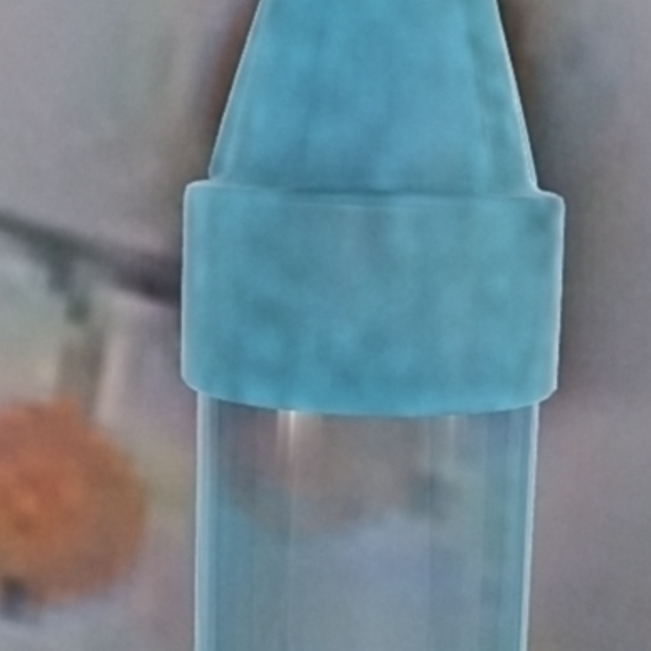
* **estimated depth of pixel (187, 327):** 116 millimeters
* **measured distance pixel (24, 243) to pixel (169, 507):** 29 millimeters
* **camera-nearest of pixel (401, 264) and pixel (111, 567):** pixel (401, 264)
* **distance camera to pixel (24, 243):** 139 millimeters
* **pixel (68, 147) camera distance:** 138 millimeters
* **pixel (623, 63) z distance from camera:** 135 millimeters
